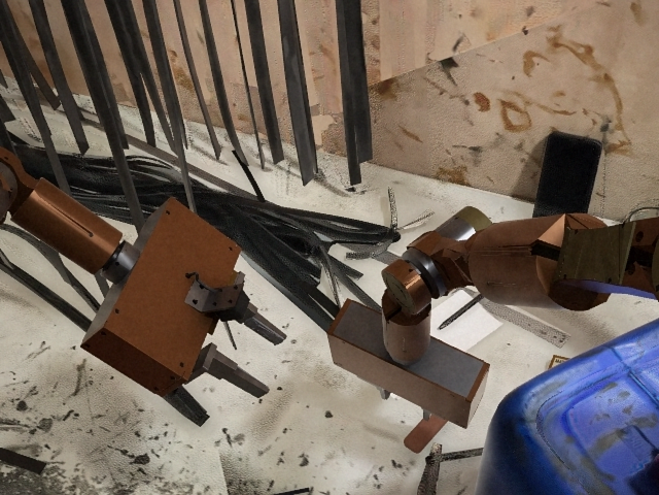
Looking through the camera, the scissors near (424, 489) are about 962 millimeters away.
The distance from the camera to the dark strip near (92, 70) exceeds that to the spot at pixel (648, 342) by 158 millimeters.
The depth gap between the spot at pixel (538, 258) and the farther spot at pixel (176, 248) is 245 millimeters.
Between the long steel ruler near (533, 322) and the spot at pixel (232, 202), the one lying at greater depth is the spot at pixel (232, 202).
Between the spot at pixel (548, 195) and the spot at pixel (163, 252), the nearer to the camera turns out to be the spot at pixel (163, 252).
The spot at pixel (384, 391) lies at roughly 957 millimeters from the camera.
The Euclidean distance from the dark strip near (92, 70) to the scissors near (424, 489) measures 566 millimeters.
